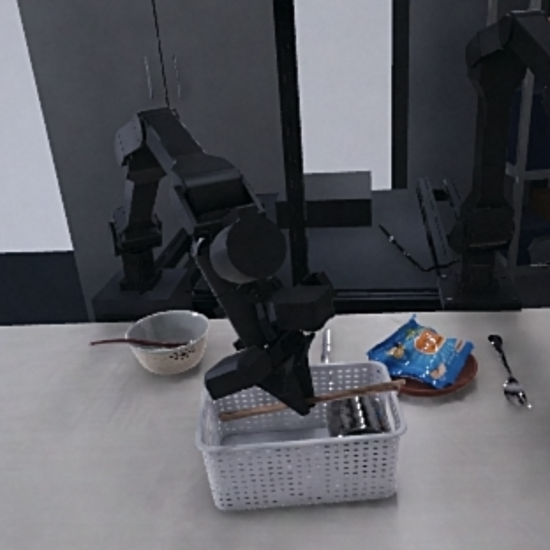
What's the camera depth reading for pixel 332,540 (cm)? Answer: 62.4 centimetres.
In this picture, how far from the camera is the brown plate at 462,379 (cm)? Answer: 84.6 centimetres.
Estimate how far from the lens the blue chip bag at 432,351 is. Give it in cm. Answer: 85.4 centimetres.
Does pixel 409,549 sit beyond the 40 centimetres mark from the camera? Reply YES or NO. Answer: YES.
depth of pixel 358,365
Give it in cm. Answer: 76.0 centimetres.
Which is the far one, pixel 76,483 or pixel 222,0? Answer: Pixel 222,0.
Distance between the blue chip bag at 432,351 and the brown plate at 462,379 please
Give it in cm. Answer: 5.4 centimetres.
